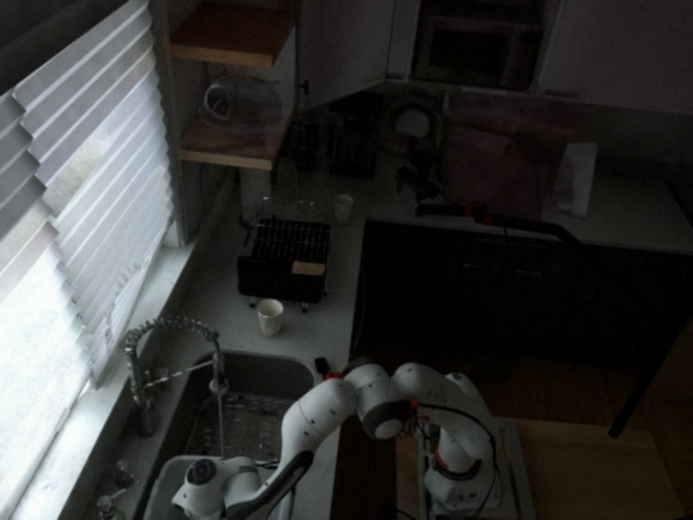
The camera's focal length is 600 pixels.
Is it the case that point (380, 192) is closer to the camera than the black rack at (266, 269)? Answer in JSON.

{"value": false}

What is the distance between the camera and the dish rack at (286, 233) in feet? Answer in JSON.

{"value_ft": 8.1}

Where along the depth axis is the faucet at (145, 418), counting from the camera in feet? Answer in JSON.

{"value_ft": 5.5}

Pick the nearer of the soap dispenser pump at (106, 502) and the kitchen tap at (217, 385). Answer in JSON.

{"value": "soap dispenser pump"}

Which is farther out, point (479, 346) or point (296, 12)? Answer in JSON.

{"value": "point (479, 346)"}

